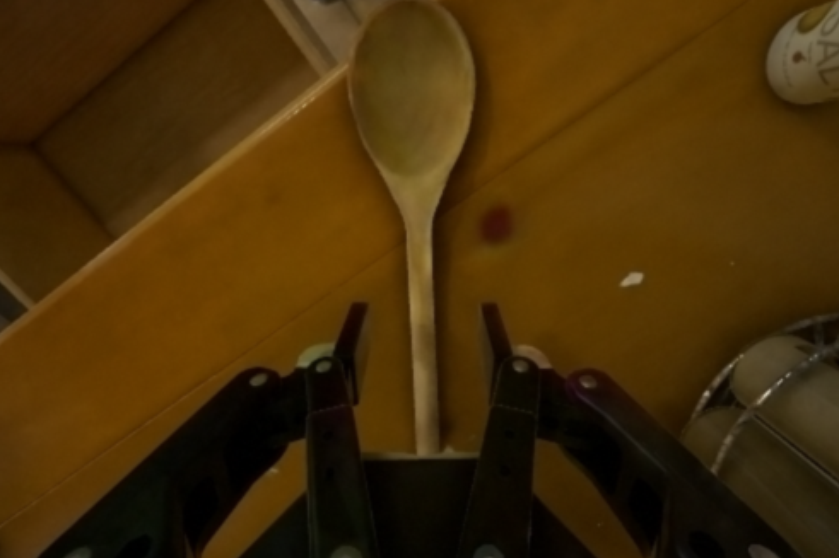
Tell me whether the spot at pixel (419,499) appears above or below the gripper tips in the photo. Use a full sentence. In the photo, the spot at pixel (419,499) is below the gripper tips.
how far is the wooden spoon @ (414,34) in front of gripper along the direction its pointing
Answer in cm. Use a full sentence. Along the tool axis, the wooden spoon @ (414,34) sits beyond the tool tip by 4.5 centimeters.
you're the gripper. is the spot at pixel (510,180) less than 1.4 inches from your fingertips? No.
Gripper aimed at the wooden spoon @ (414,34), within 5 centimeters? No.
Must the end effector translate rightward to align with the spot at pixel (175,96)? No.
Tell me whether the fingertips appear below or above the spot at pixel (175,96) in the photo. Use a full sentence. The fingertips appear below the spot at pixel (175,96) in the photo.
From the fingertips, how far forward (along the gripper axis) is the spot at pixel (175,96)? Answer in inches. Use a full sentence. Along the tool axis, the spot at pixel (175,96) sits beyond the tool tip by 12.0 inches.
